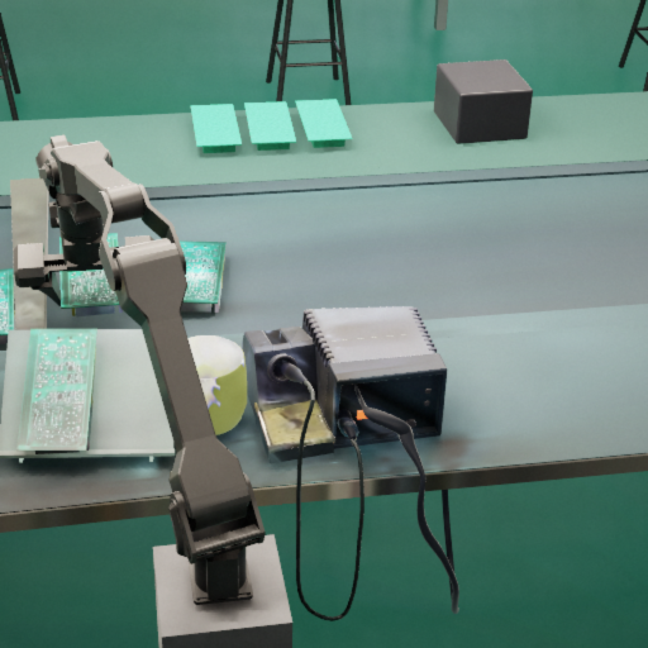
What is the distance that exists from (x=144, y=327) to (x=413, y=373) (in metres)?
0.357

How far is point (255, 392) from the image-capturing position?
5.533 ft

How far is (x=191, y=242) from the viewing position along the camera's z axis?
2.043 m

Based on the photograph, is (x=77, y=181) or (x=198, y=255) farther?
(x=198, y=255)

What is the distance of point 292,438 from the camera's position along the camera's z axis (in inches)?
64.07

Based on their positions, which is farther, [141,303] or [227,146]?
[227,146]

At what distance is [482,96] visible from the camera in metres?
2.367

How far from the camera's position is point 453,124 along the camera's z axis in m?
2.411

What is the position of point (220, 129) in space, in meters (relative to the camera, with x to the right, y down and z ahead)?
(-0.188, -0.353, 2.382)

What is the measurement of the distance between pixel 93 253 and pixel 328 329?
32.5 cm

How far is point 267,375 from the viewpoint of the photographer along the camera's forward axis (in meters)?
1.667

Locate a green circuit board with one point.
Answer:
[53,380]

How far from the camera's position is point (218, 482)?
4.549 feet

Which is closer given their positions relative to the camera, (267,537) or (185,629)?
(185,629)

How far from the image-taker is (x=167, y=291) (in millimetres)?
1427

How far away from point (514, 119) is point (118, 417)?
3.602ft

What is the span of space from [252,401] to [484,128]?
917 mm

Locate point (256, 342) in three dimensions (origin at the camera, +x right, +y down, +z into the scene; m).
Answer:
(-0.087, 0.024, 1.691)
